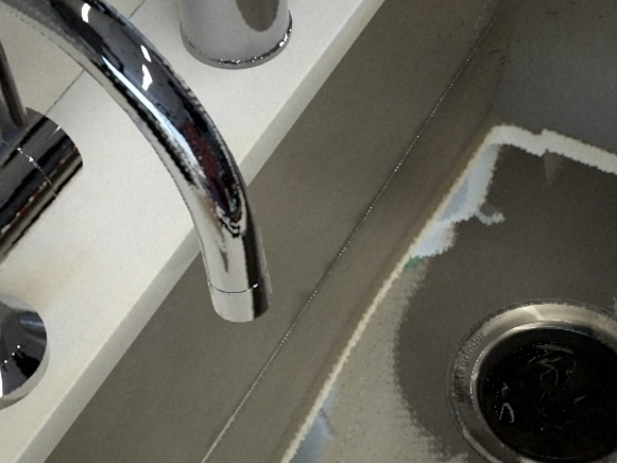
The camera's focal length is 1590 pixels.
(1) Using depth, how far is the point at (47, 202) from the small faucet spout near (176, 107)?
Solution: Close to 18.2 centimeters.
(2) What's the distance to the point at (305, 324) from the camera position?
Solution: Its depth is about 82.5 centimeters.
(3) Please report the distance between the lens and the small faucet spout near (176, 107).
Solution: It's roughly 40.3 centimeters from the lens.
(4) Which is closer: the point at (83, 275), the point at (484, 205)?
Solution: It's the point at (83, 275).
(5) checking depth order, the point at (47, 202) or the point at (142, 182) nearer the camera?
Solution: The point at (47, 202), I think.
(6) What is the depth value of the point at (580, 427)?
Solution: I'd estimate 80.9 centimeters.
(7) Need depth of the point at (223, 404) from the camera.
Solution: Close to 77.2 centimeters.
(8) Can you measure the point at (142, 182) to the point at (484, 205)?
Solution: Around 26.8 centimeters, point to point.
